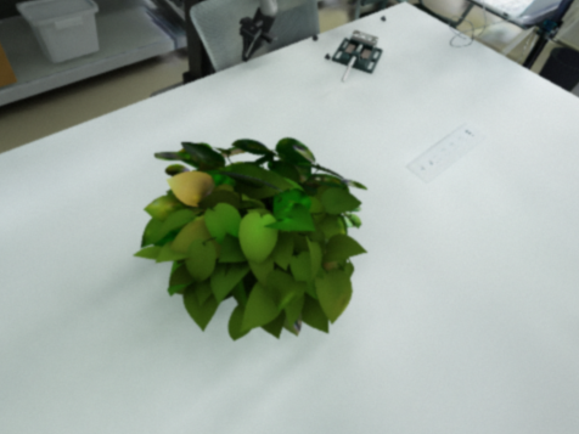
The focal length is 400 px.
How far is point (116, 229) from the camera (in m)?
0.78
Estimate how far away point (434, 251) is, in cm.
84.3
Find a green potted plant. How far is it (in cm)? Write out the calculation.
Pixel: (239, 219)
Endpoints: (142, 239), (354, 239)
Size in the image = 354 − 142 = 212 px
Real size ≈ 29.3 cm
Depth = focal length × real size ÷ size in the image = 400 × 29.3 ÷ 212 = 55.3 cm
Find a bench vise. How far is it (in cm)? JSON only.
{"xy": [353, 57], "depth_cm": 121.6}
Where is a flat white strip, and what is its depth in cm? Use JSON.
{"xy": [460, 146], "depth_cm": 107.0}
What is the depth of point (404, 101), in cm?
117.2
